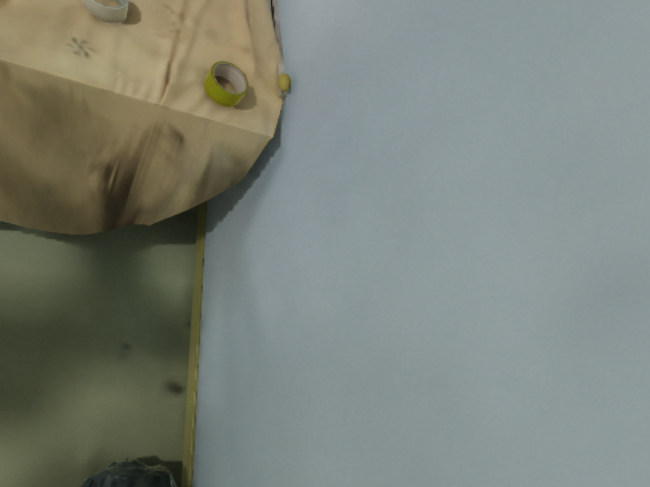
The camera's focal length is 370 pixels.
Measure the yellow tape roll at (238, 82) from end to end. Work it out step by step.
True size ≈ 8.9 cm
Endpoints: (211, 68), (241, 99)
Size in the image = √((241 − 211)² + (99 − 68)²) = 43 px
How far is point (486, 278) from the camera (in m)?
0.405
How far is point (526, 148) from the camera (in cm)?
39.2
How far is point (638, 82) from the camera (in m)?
0.317
